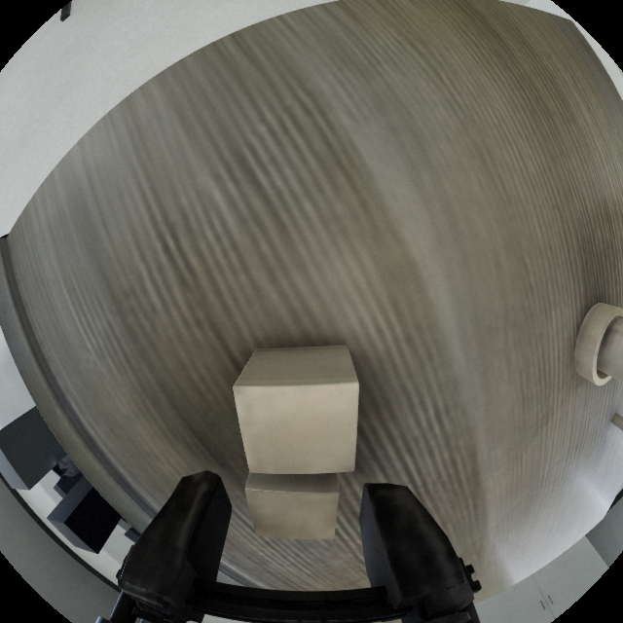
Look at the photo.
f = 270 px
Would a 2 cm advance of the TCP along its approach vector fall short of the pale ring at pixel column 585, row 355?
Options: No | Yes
No
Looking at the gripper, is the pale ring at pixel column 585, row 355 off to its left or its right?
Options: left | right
right
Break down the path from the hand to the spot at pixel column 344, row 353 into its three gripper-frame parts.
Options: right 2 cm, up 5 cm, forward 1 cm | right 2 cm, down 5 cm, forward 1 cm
right 2 cm, up 5 cm, forward 1 cm
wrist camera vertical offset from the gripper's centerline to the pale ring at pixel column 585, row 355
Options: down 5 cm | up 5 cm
up 5 cm
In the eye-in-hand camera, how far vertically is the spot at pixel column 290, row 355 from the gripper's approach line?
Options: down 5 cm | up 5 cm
up 5 cm
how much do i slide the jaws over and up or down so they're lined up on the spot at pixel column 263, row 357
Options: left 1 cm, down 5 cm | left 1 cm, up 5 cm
left 1 cm, up 5 cm
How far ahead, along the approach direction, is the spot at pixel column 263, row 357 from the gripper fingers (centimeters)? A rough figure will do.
1 cm.
